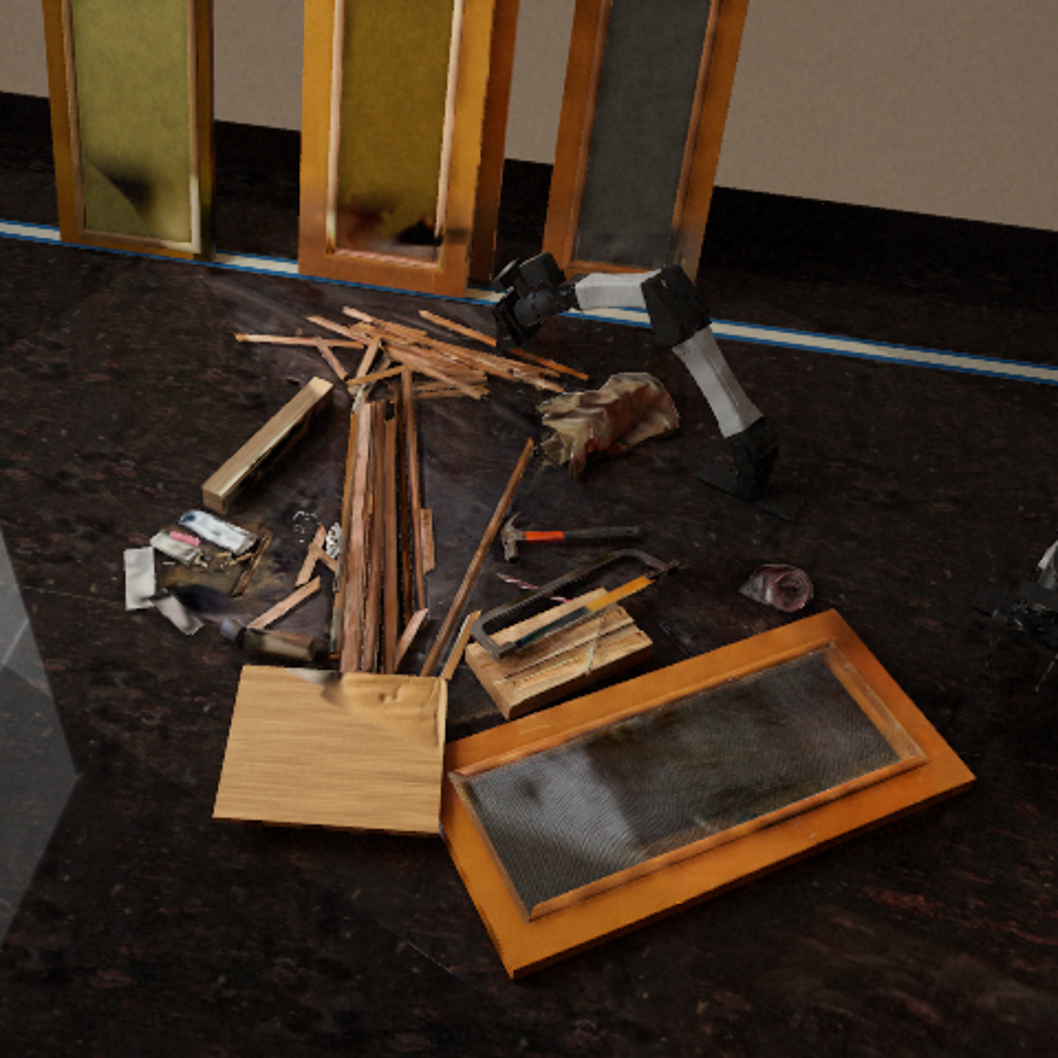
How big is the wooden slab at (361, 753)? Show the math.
Actual size ≈ 32.9 cm
Edges: (227, 745), (442, 759)
Size in the image = √((442 - 227)² + (759 - 745)²) = 215 px
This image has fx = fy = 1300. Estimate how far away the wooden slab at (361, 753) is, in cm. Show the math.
Distance from the camera = focal length · actual size / size in the image = 1300 · 32.9 / 215 = 198.9 cm
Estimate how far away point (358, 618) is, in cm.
220.0
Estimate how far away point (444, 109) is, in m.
2.657
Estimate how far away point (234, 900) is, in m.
1.874
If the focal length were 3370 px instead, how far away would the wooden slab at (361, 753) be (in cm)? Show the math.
Distance from the camera = focal length · actual size / size in the image = 3370 · 32.9 / 215 = 515.7 cm
